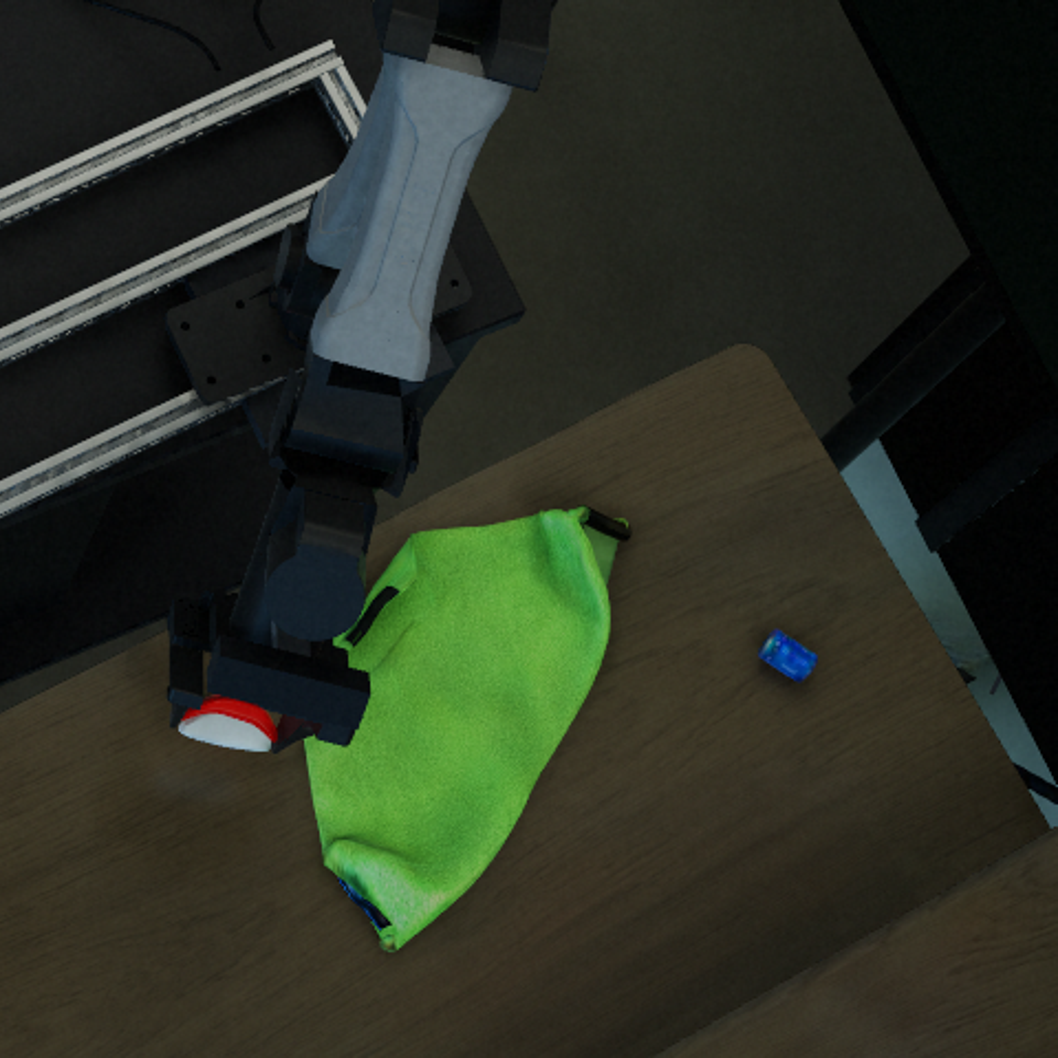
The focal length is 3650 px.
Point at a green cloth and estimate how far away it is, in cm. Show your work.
Position in the image: (459, 754)
Edges: (339, 881), (547, 511)
Size in pixels = sqrt((547 - 339)^2 + (881 - 511)^2) = 424 px
Physical size: about 27.9 cm
Distance from the camera = focal length * physical size / size in pixels = 3650 * 27.9 / 424 = 240.2 cm
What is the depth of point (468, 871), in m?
2.31
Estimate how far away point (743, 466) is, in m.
2.43
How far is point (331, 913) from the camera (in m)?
2.29
